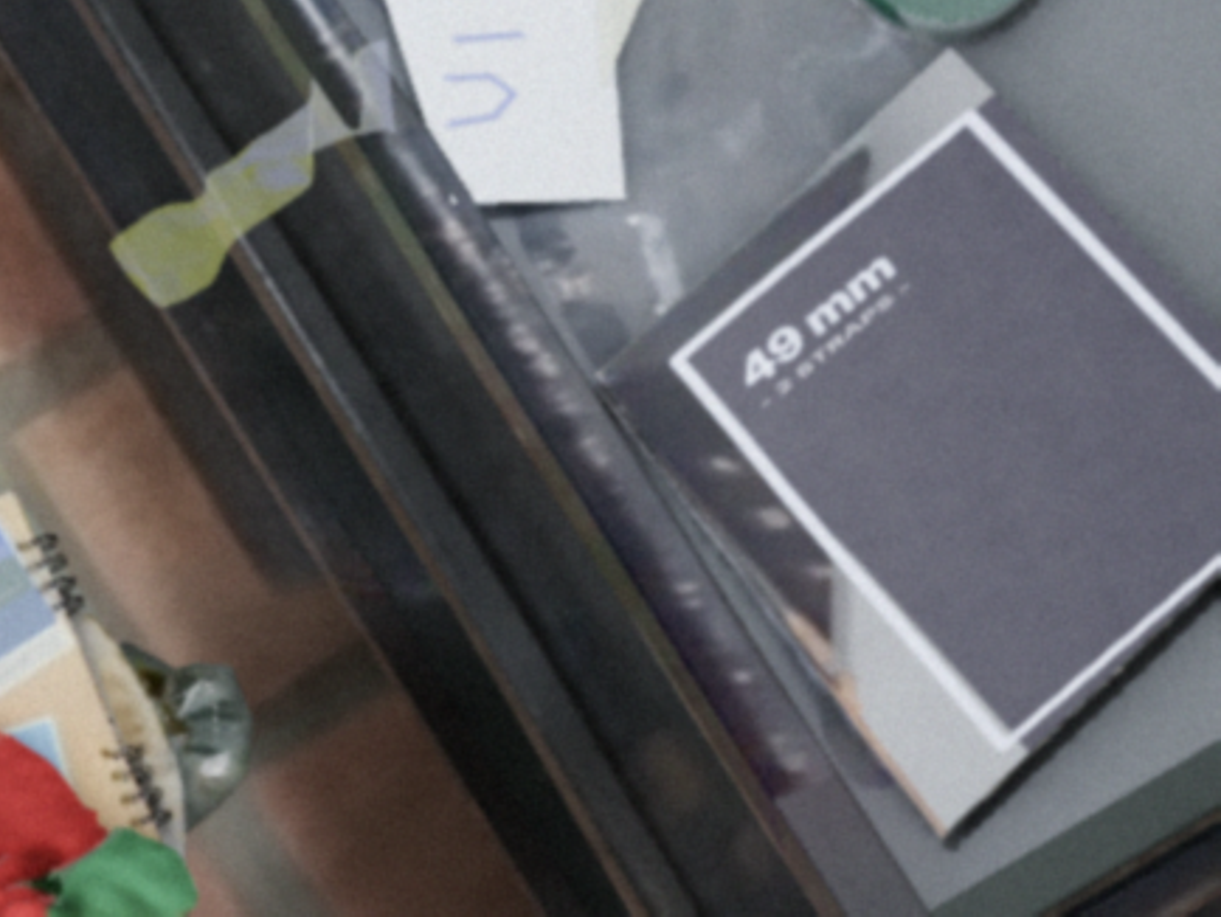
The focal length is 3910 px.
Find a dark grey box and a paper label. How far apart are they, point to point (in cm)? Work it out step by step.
Dark grey box: at (966, 389), depth ~ 142.2 cm
Paper label: at (527, 102), depth ~ 147.3 cm
Offset across the image ~ 19.0 cm
Depth offset = 147.3 - 142.2 = 5.1 cm
Straight-line distance = sqrt(offset across the image**2 + depth offset**2) = sqrt(19.0**2 + 5.1**2) = 19.7 cm
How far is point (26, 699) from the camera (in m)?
1.799
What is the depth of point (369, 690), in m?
2.479
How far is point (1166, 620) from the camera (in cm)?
139.2
